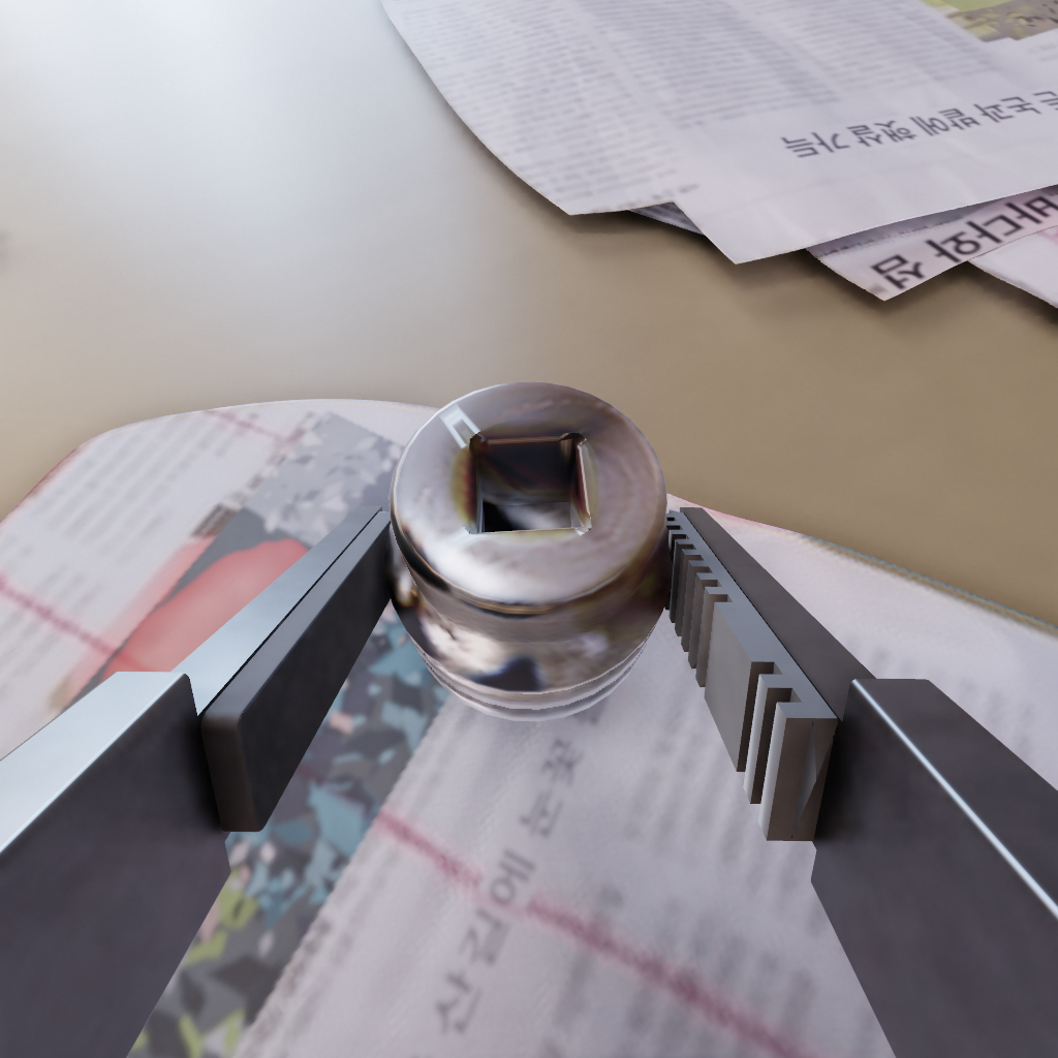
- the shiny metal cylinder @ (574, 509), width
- around 40 mm
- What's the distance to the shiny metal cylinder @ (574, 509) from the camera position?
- around 83 mm
